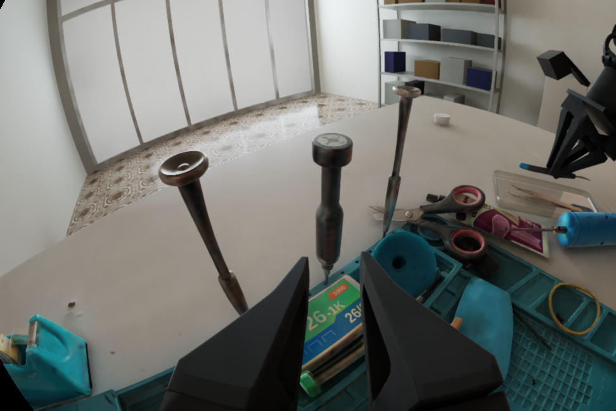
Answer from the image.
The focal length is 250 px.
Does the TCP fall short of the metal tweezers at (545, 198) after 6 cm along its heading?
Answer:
yep
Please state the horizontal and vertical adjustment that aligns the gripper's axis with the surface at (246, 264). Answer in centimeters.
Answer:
In the end effector's frame, pointing the fingers straight at the surface at (246, 264) calls for a shift of 7 cm to the left and 7 cm down.
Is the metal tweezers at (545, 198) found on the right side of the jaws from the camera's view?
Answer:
yep
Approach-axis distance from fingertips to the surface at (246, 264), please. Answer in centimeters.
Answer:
7 cm from the fingertips.
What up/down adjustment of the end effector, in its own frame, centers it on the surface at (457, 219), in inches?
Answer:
The gripper's vertical error to the surface at (457, 219), expressed in its own frame, is 2 in down.
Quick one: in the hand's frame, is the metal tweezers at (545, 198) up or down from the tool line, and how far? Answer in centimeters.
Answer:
The up/down offset of the metal tweezers at (545, 198) from the tool axis, in the gripper frame, is 3 cm down.
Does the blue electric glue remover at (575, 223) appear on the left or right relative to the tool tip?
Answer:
That's right.
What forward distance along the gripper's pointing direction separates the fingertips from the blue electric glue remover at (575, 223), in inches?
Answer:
2 in ahead.
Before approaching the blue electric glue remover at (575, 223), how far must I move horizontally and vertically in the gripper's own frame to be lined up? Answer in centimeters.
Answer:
Go 23 cm to the right and 2 cm down.
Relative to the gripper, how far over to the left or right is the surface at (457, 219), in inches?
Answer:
5 in to the right, more or less.
